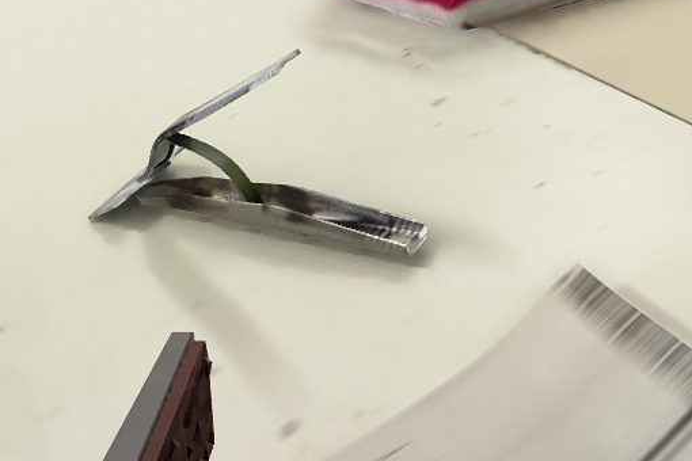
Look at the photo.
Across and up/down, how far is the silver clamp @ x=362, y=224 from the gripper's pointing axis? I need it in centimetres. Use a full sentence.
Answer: To line the gripper up with the silver clamp @ x=362, y=224 in its own frame, it should move 3.7 cm left and 9.6 cm down.
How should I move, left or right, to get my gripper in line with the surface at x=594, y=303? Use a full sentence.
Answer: Compared with the jaws, the surface at x=594, y=303 is off to the right.
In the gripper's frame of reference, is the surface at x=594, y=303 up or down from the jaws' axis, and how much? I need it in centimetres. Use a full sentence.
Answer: For the arm to point straight at the surface at x=594, y=303, its up/down shift in the end effector's frame is 8.5 cm down.
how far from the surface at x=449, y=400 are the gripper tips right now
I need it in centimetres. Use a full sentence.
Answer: From the fingertips, the distance to the surface at x=449, y=400 comes to 19.5 cm.
